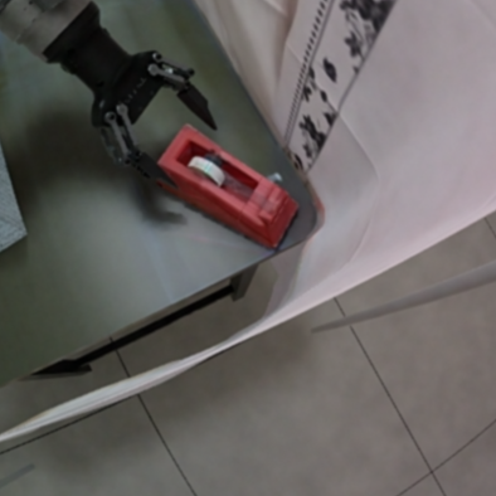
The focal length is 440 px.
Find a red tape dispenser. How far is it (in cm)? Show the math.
Pixel: (223, 181)
Edge pixels: (166, 150), (290, 221)
Span in the image = sqrt((290 - 166)**2 + (221 - 150)**2) = 143 px
Physical span ~ 16.2 cm
Depth = focal length * physical span / span in the image = 440 * 16.2 / 143 = 49.8 cm
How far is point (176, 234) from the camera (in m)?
0.496
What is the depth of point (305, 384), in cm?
116.3
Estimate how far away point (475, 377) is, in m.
1.237
